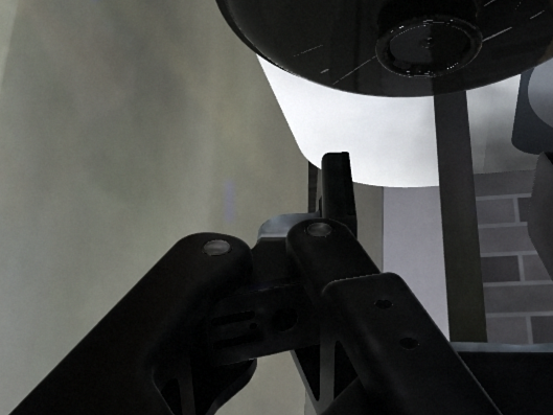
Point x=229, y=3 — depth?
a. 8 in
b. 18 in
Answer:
a
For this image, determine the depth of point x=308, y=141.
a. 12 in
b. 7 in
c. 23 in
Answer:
a
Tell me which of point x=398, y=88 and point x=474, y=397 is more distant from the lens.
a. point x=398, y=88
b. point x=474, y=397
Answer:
a
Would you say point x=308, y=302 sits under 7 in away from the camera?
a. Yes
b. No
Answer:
a
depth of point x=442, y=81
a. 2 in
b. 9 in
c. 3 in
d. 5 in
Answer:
b
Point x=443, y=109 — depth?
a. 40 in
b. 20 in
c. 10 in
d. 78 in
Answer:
c
